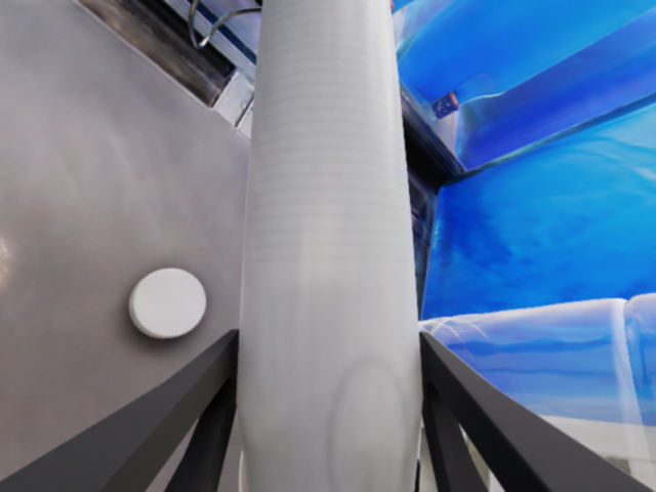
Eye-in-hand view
The camera depth at the white bottle cap @ (179, 301) is 21.9 cm.
Comparing point (625, 100) with point (256, 195), the nearer to the camera is point (256, 195).
Behind point (197, 406), at a greater camera distance, sits point (234, 64), by 25.5 cm.
For point (367, 45) versus point (547, 254), the deeper object is point (547, 254).
